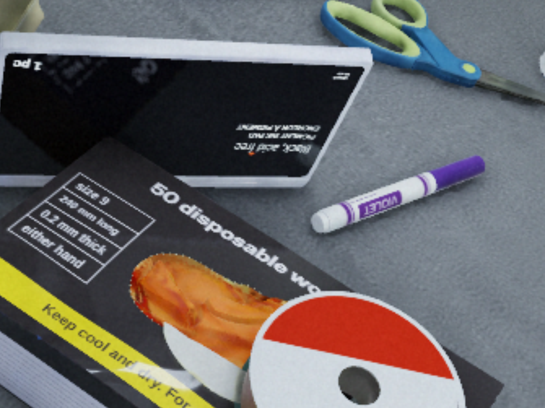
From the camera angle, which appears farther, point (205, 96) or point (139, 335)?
point (205, 96)

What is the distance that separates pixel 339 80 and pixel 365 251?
0.394ft

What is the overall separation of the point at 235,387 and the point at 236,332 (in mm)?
32

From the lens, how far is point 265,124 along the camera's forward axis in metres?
0.588

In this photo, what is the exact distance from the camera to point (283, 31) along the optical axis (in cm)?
77.8

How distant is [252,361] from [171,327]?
0.052 meters

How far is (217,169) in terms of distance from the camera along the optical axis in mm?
617

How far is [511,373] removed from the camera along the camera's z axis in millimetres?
605

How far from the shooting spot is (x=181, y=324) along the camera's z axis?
499 millimetres

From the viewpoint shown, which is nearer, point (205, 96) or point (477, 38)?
point (205, 96)

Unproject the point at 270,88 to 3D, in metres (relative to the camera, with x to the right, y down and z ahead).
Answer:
(-0.001, -0.060, 0.562)

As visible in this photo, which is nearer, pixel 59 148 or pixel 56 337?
pixel 56 337

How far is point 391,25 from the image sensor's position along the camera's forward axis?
0.793m

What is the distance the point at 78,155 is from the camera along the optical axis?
0.579 metres

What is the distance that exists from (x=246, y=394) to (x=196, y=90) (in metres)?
0.170

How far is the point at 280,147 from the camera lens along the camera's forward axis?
0.610 meters

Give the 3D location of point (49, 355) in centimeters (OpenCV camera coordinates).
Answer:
(-10.0, 6.8, 47.2)
